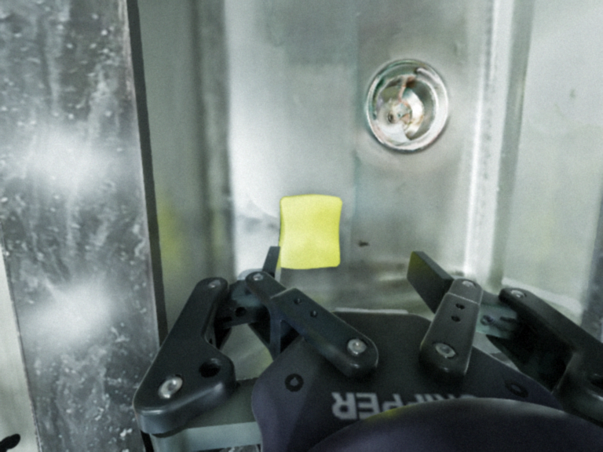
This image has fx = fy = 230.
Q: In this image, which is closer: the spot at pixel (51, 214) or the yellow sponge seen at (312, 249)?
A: spot at pixel (51, 214)
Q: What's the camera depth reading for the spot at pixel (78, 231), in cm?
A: 15.0
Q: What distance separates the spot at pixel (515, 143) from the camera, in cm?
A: 28.0
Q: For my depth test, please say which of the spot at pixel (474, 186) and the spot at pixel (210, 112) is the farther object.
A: spot at pixel (474, 186)
